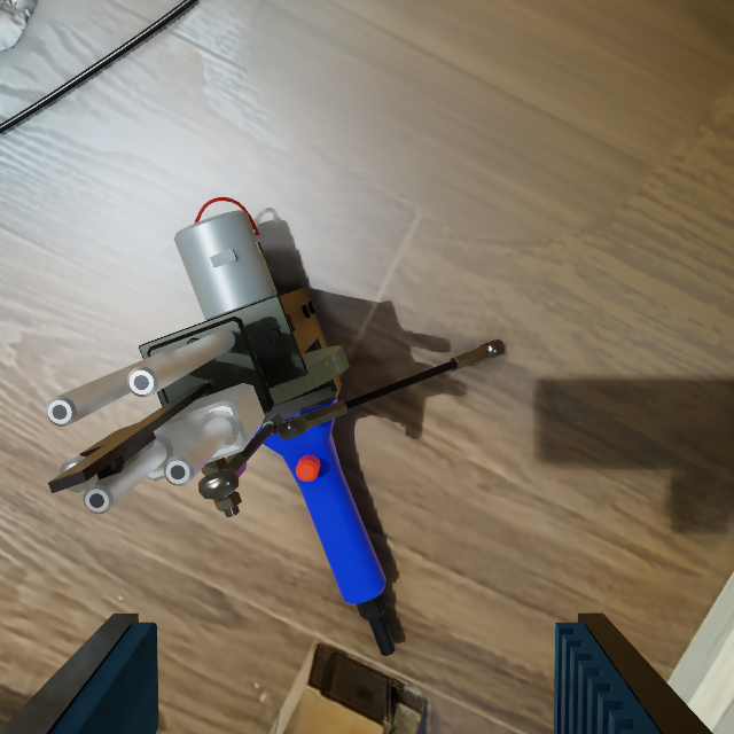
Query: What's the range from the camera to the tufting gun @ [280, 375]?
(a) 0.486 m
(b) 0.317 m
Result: b
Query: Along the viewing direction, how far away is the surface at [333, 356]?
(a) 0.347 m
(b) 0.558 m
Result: a
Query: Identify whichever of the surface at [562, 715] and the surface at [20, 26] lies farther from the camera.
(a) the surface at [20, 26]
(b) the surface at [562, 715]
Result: a
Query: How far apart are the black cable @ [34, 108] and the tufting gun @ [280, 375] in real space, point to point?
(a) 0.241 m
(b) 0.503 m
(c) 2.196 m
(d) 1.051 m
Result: a
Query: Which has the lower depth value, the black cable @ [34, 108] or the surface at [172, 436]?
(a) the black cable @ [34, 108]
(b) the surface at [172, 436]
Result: b
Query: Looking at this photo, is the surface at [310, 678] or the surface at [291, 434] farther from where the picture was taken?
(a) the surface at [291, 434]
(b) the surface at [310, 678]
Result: b
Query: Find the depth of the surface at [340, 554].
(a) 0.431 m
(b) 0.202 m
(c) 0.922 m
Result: a
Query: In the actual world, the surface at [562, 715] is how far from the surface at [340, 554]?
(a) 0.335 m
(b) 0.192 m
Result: a
